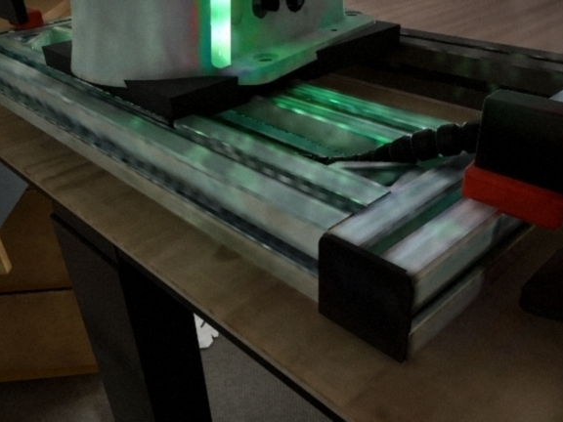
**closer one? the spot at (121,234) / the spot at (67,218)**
The spot at (121,234) is closest.

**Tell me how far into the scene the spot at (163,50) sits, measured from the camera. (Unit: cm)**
It's 31.0 cm away.

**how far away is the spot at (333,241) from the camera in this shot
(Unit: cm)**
I'd estimate 18.9 cm.

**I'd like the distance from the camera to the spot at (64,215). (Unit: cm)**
The depth is 38.2 cm.

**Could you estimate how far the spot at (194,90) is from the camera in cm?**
Roughly 29.6 cm.

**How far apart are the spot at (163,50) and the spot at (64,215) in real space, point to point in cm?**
Estimated: 14.8 cm.

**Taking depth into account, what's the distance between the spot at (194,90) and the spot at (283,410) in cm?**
That's roughly 94.2 cm.

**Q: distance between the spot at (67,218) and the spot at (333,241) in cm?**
Roughly 25.4 cm.

